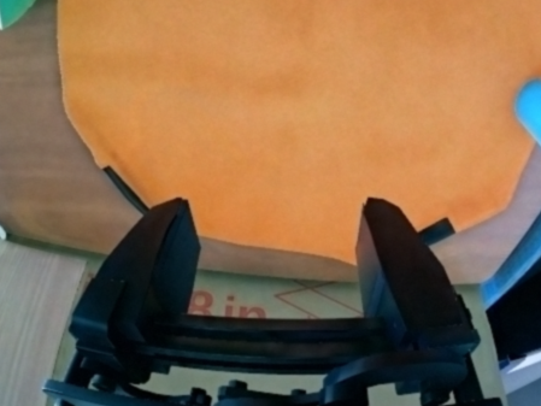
What's the distance to the spot at (x=34, y=35) from the camera position in cm? Tell me briefly.
It's about 13.6 cm away.
What's the distance to the spot at (x=162, y=128) from the camera position in cm? Tell me briefly.
It's about 17.3 cm away.
What's the distance to the spot at (x=177, y=299) from the camera position in cm? Tell me briefly.
It's about 8.6 cm away.
What's the distance to the spot at (x=205, y=186) from the camera position in cm? Tell me briefly.
It's about 19.8 cm away.
What's the distance to the spot at (x=466, y=106) from the camera position in cm? Tell me briefly.
It's about 15.5 cm away.
